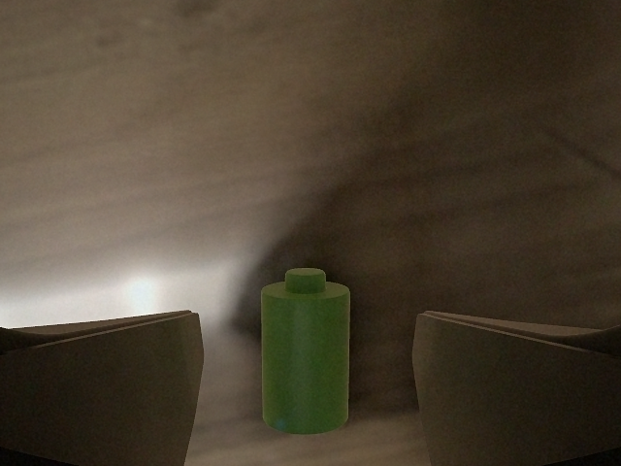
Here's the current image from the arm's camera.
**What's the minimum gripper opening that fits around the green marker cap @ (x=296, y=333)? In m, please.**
Around 0.016 metres.

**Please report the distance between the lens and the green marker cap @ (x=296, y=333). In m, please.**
Around 0.122 metres.

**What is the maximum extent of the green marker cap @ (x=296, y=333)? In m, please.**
Around 0.030 metres.

